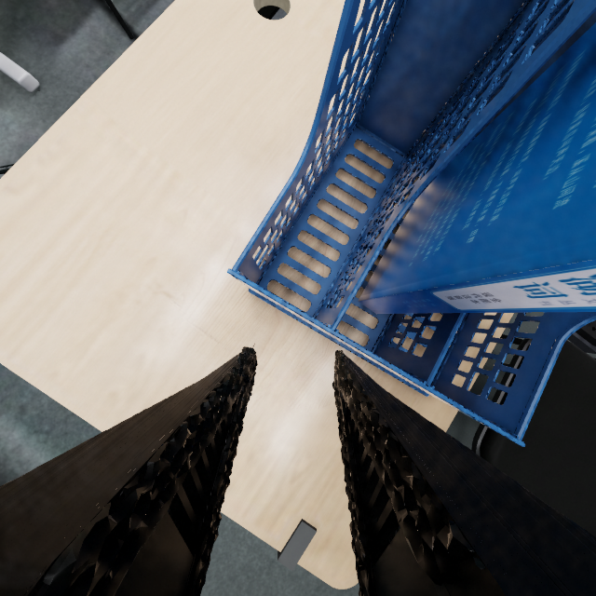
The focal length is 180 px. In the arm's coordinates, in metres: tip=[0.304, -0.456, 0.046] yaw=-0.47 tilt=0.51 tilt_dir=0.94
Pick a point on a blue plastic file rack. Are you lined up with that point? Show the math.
Blue plastic file rack: at (479, 55)
Going straight down, the gripper lands at: (288, 331)
Error right in the picture ≈ 0.139 m
Error up in the picture ≈ 0.237 m
Picture right, in the arm's axes = (cos(yaw), sin(yaw)) = (cos(-0.47), sin(-0.47)) = (0.892, -0.453)
Picture up, in the arm's axes = (-sin(yaw), cos(yaw)) = (0.453, 0.892)
Move = error right × picture right + error up × picture up = 0.139 × (0.892, -0.453) + 0.237 × (0.453, 0.892) = (0.231, 0.148) m
Goal = tip + move = (0.304, -0.456) + (0.231, 0.148) = (0.535, -0.308) m
Length of the move = √(0.231² + 0.148²) = 0.274 m
Lined up (within 0.02 m)? 0.274 ≥ 0.02, so no
